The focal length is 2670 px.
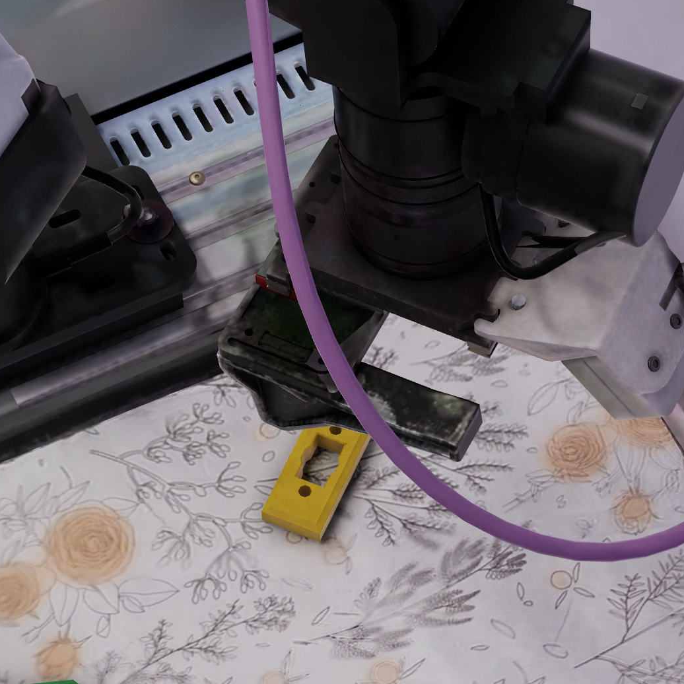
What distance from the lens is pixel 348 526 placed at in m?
1.18

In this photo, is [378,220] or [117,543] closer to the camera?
[378,220]

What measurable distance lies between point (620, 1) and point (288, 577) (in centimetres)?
30.0

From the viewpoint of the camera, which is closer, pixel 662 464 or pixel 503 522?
pixel 503 522

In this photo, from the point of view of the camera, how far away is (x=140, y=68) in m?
1.31

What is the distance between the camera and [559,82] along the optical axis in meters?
0.86

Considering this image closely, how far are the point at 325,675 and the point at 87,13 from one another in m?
0.37

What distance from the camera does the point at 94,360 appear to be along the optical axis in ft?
4.02

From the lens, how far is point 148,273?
3.994 ft

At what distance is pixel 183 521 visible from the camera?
118.4 cm

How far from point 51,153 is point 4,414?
0.527 ft

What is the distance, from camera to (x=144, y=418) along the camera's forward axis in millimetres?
1211

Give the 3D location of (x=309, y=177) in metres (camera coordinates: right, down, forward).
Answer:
(-0.012, -0.061, 0.998)

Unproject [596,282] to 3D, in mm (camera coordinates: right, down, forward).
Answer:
(90, -21, 947)

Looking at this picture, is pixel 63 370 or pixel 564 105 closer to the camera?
pixel 564 105

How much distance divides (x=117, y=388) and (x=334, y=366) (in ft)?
1.46

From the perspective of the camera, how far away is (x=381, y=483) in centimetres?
119.3

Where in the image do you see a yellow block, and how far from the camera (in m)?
(297, 506), 1.173 m
